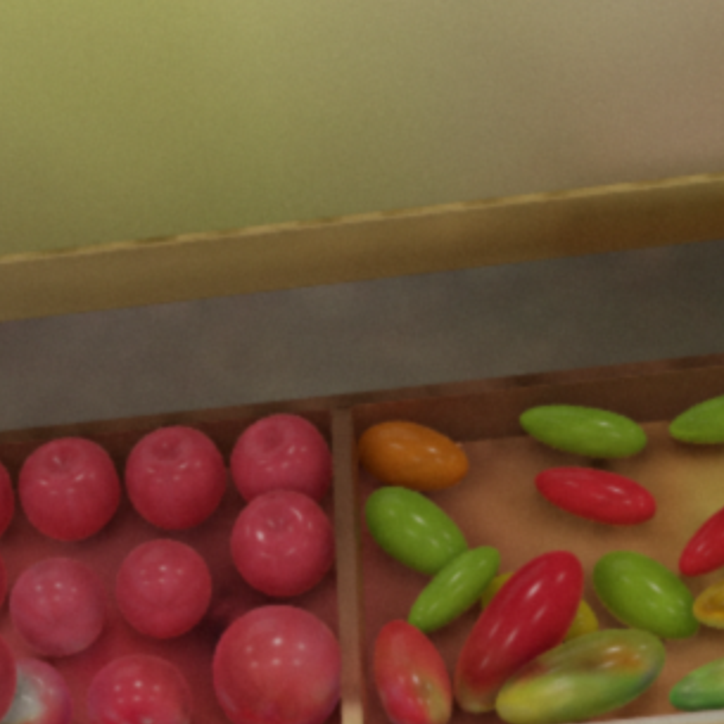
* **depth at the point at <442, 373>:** 2.00 meters
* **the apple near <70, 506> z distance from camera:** 1.84 meters
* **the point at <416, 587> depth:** 1.82 meters
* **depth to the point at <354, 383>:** 2.01 meters
